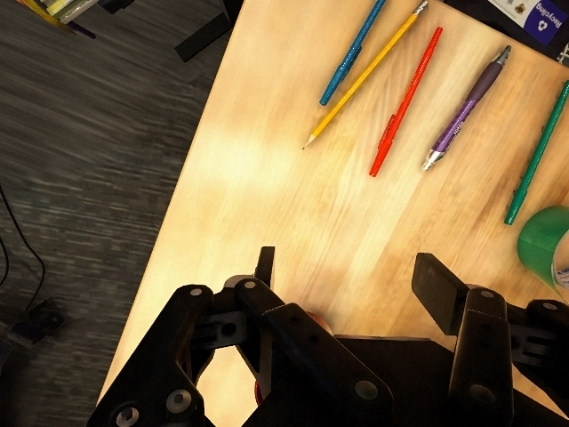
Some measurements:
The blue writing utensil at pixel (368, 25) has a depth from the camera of 11.7 inches.
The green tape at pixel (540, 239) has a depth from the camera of 12.8 inches.
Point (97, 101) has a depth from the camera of 49.6 inches.
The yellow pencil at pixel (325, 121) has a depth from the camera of 12.5 inches.
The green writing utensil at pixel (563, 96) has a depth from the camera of 12.4 inches.
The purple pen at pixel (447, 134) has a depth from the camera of 12.5 inches.
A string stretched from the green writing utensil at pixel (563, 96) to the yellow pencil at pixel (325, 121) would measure 9.4 inches.
